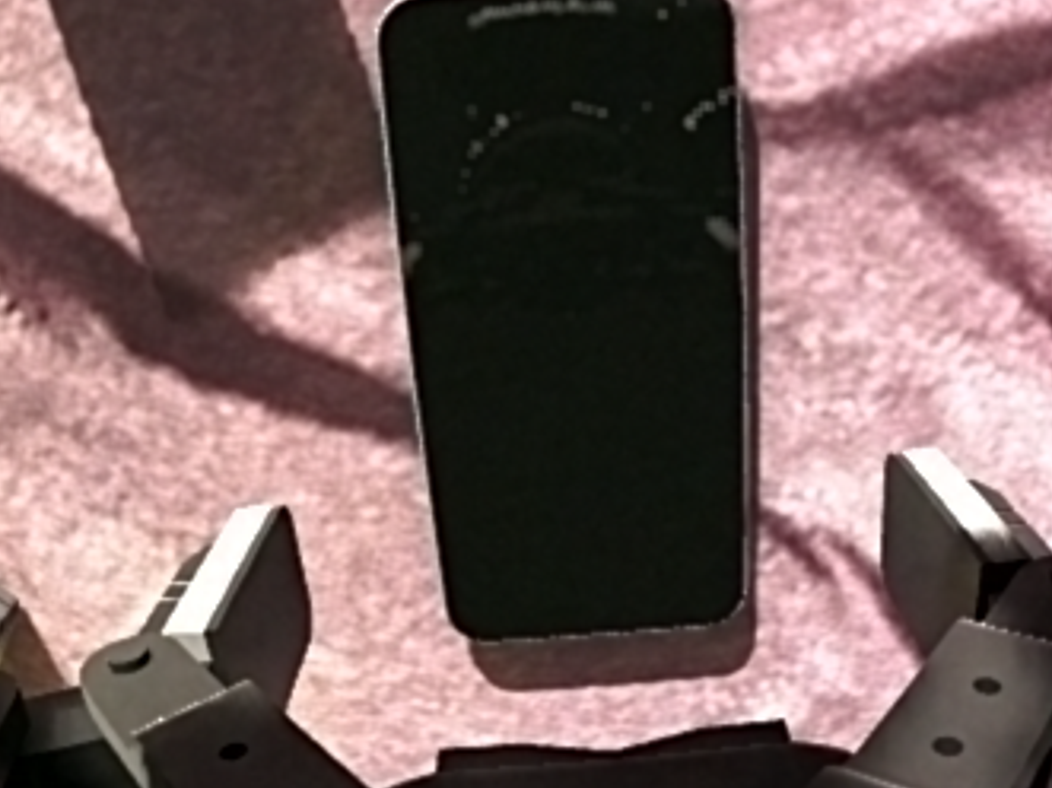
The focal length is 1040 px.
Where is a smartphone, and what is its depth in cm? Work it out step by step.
Location: (640, 300)
Edge pixels: (403, 319), (746, 295)
Size in the image = sqrt((746 - 403)^2 + (319 - 295)^2) = 344 px
Real size: about 7.1 cm
Depth = focal length * real size / size in the image = 1040 * 7.1 / 344 = 21.5 cm
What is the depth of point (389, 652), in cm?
25.4
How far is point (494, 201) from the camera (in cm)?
20.2
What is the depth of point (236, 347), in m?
0.221
